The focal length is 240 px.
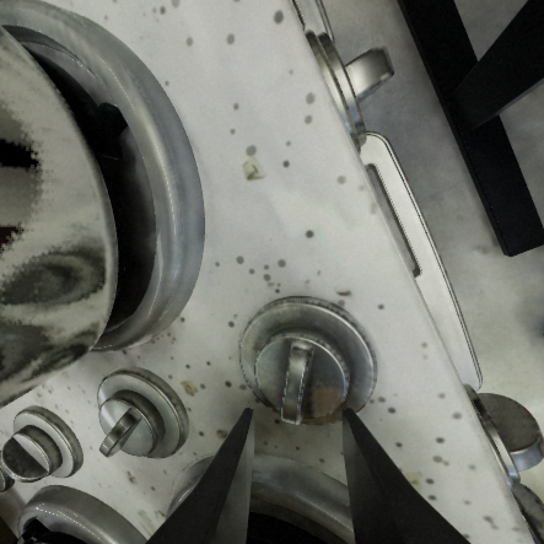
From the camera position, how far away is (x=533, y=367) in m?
0.538

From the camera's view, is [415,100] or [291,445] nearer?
[291,445]

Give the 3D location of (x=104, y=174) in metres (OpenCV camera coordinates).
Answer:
(-0.054, -0.031, 0.086)

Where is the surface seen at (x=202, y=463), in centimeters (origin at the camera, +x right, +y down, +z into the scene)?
(-3.5, 9.7, 12.3)

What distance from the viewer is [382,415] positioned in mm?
88

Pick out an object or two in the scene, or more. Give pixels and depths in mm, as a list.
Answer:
- oven knob (371, 66): 94 mm
- hob knob (294, 356): 74 mm

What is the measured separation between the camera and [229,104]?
82 millimetres

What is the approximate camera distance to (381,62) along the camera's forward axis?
0.095 metres

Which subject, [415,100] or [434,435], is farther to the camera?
[415,100]

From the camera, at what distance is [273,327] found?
0.290 feet

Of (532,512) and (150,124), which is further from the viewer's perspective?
(532,512)

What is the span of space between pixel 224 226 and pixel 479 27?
0.707 meters

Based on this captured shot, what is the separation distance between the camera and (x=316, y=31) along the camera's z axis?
177 mm

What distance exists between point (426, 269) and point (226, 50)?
18.6 cm

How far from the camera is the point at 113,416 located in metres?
0.120

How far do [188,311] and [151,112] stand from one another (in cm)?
7.1

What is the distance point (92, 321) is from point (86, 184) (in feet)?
0.123

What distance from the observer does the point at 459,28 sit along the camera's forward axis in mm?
436
